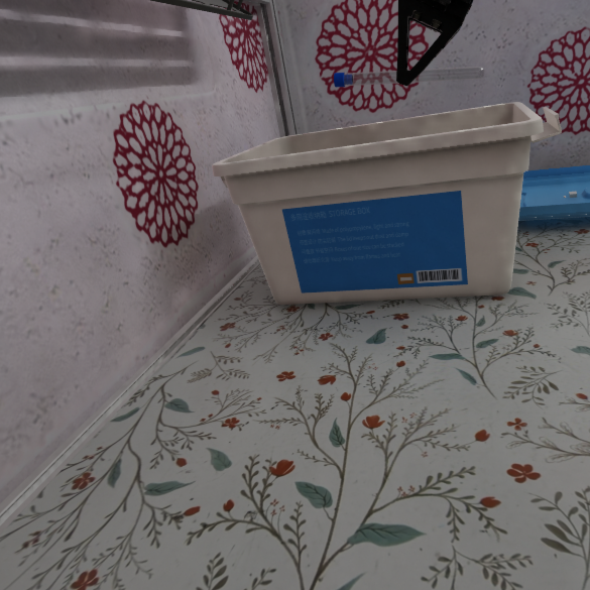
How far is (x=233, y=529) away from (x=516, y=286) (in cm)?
38.3

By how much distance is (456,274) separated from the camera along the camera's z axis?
1.709 feet

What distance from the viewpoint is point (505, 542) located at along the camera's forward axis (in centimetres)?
26.2

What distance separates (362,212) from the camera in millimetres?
516

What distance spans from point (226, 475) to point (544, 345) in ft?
0.90

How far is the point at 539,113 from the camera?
0.89 m

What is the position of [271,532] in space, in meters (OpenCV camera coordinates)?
(-0.013, 0.135, 0.299)

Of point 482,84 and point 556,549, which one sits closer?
point 556,549

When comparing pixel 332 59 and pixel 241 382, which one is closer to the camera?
pixel 241 382

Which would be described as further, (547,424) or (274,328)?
(274,328)

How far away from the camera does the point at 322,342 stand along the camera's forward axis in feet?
1.64

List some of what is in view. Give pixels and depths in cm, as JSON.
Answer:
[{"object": "clear tube", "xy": [445, 74], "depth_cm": 52.7}, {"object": "white plastic bin", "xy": [325, 209], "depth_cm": 52.6}]

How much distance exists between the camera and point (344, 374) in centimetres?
43.9

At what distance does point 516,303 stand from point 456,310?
0.06 m

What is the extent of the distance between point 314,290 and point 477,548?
0.35 metres

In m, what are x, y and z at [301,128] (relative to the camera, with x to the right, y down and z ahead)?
(0.013, -0.335, 1.021)

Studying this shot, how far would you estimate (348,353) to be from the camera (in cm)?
47.1

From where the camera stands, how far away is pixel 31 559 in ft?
1.04
